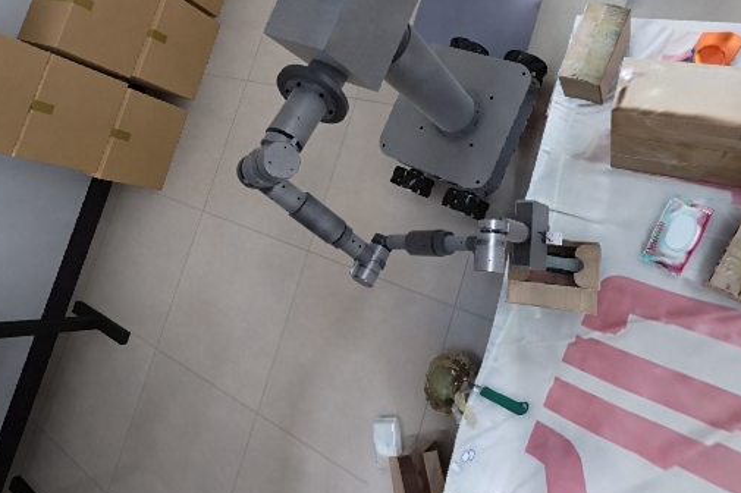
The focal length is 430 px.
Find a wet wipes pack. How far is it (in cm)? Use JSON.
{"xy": [680, 214], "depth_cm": 101.7}
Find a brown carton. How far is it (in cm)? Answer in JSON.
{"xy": [580, 78], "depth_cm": 110.4}
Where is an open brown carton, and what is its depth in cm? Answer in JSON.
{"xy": [421, 462], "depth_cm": 156.3}
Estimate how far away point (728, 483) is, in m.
0.949
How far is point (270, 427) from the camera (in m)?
2.018
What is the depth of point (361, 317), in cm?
194.1
